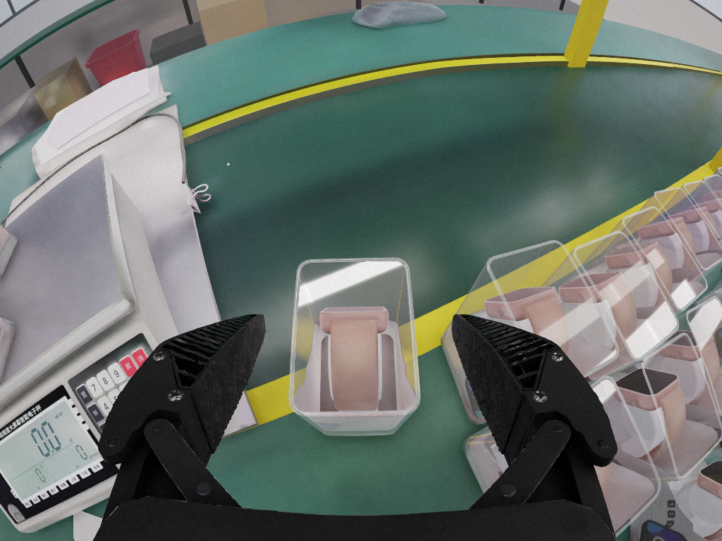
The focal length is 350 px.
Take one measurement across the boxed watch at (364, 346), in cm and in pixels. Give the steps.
True size ≈ 6.3 cm
Endpoints: (291, 346), (416, 346)
Size in the image = 416 − 291 = 125 px
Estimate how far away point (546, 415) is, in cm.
7.9
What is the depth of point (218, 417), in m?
0.102
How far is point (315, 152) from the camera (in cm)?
46.0
